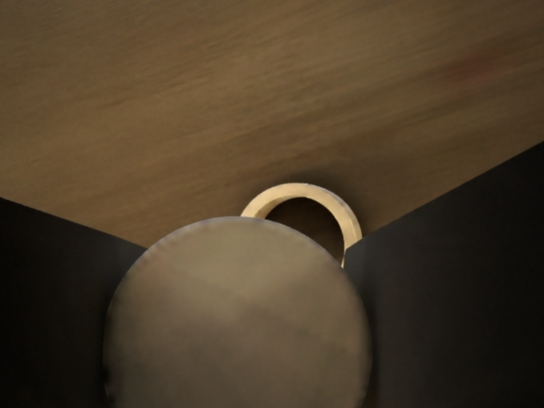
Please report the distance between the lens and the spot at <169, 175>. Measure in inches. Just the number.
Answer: 7.8
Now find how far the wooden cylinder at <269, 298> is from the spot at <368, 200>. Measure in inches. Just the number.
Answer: 4.9
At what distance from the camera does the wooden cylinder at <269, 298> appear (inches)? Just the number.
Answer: 2.2
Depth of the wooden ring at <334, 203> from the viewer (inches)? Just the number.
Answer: 6.5
